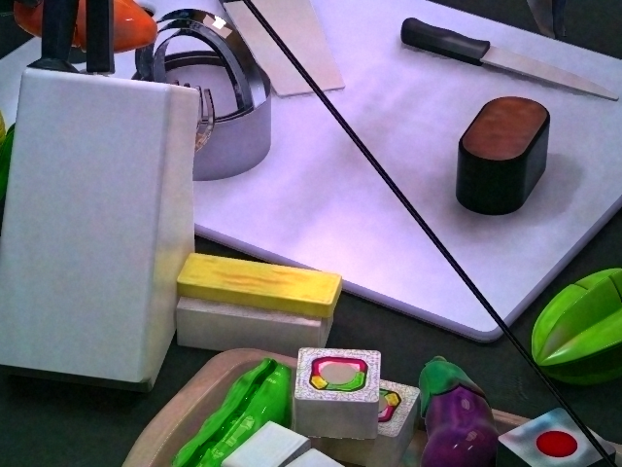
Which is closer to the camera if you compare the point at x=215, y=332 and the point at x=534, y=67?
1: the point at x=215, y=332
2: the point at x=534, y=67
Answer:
1: the point at x=215, y=332
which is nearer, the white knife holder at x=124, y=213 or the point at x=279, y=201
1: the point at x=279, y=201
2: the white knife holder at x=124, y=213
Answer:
2: the white knife holder at x=124, y=213
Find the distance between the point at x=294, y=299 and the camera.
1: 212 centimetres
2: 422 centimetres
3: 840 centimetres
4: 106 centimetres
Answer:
4: 106 centimetres
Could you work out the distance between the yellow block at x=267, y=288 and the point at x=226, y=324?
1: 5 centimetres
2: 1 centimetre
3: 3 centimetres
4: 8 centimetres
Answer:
3: 3 centimetres
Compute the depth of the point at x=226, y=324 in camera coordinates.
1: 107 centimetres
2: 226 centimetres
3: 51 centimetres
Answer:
1: 107 centimetres
